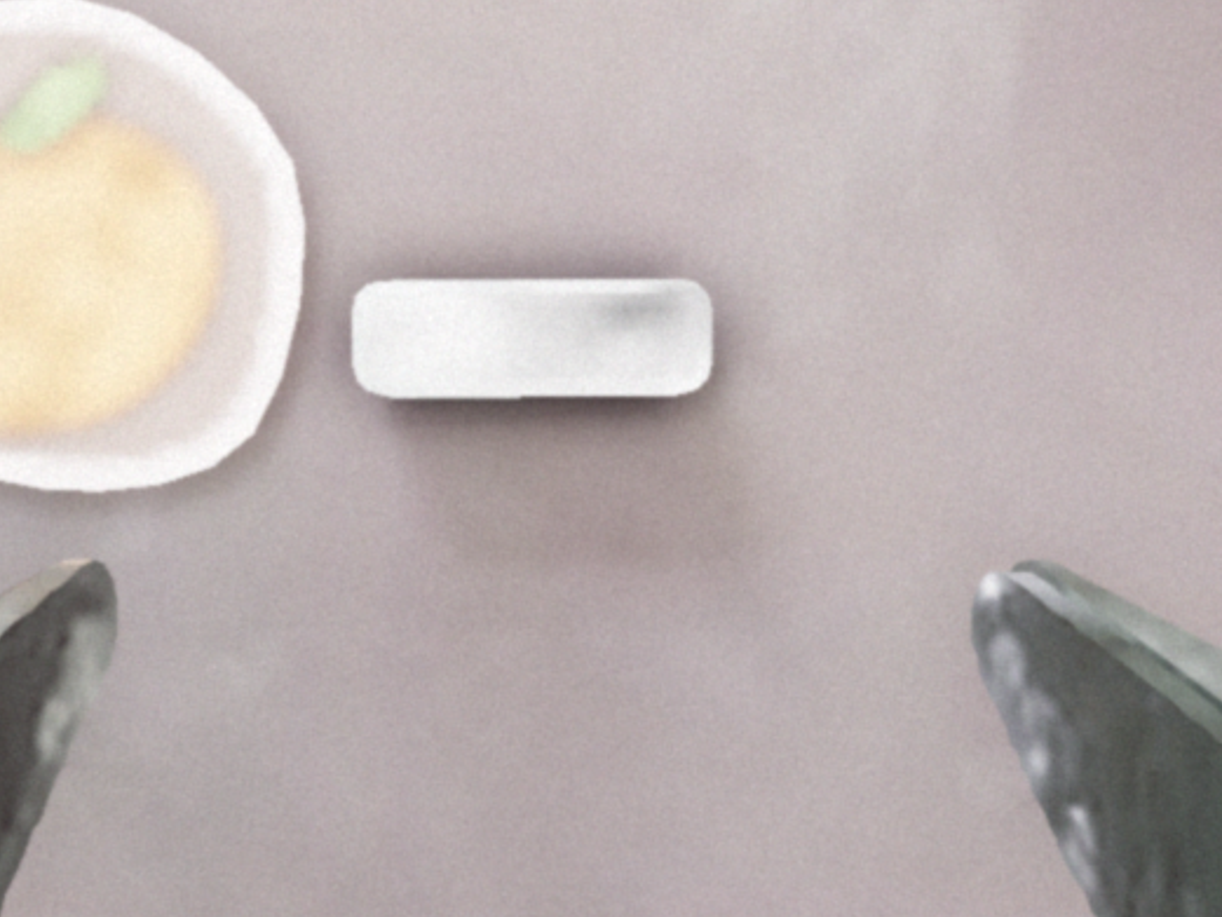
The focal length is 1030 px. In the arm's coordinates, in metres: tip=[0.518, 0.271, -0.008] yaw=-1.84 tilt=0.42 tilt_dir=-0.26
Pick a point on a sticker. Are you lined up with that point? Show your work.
Sticker: pixel (55, 202)
Where the gripper would land: (544, 524)
Gap right in the picture ≈ -0.058 m
Gap up in the picture ≈ 0.038 m
Picture right, in the arm's axes = (cos(yaw), sin(yaw)) = (cos(-1.84), sin(-1.84)) = (-0.266, -0.964)
Picture up, in the arm's axes = (-sin(yaw), cos(yaw)) = (0.964, -0.266)
Move = gap right * picture right + gap up * picture up = -0.058 * (-0.266, -0.964) + 0.038 * (0.964, -0.266) = (0.052, 0.046) m
Target = tip + move = (0.518, 0.271) + (0.052, 0.046) = (0.570, 0.317) m
Distance to move = sqrt(0.052^2 + 0.046^2) = 0.069 m
Lined up (within 0.02 m)? 0.069 >= 0.02, so no
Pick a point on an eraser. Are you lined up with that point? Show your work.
Eraser: pixel (404, 322)
Where the gripper would land: (544, 524)
Gap right in the picture ≈ -0.016 m
Gap up in the picture ≈ 0.023 m
Picture right, in the arm's axes = (cos(yaw), sin(yaw)) = (cos(-1.84), sin(-1.84)) = (-0.266, -0.964)
Picture up, in the arm's axes = (-sin(yaw), cos(yaw)) = (0.964, -0.266)
Move = gap right * picture right + gap up * picture up = -0.016 * (-0.266, -0.964) + 0.023 * (0.964, -0.266) = (0.026, 0.009) m
Target = tip + move = (0.518, 0.271) + (0.026, 0.009) = (0.544, 0.280) m
Distance to move = sqrt(0.026^2 + 0.009^2) = 0.028 m
Lined up (within 0.02 m)? 0.028 >= 0.02, so no
